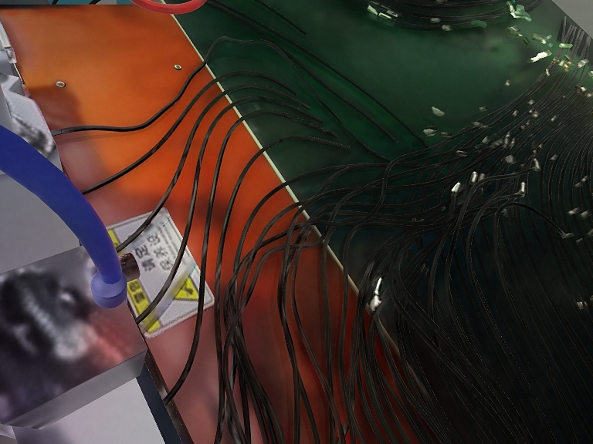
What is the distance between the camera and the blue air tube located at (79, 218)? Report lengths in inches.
2.6 in

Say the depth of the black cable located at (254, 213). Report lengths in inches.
11.5 in

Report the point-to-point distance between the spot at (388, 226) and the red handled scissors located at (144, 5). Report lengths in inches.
9.7 in

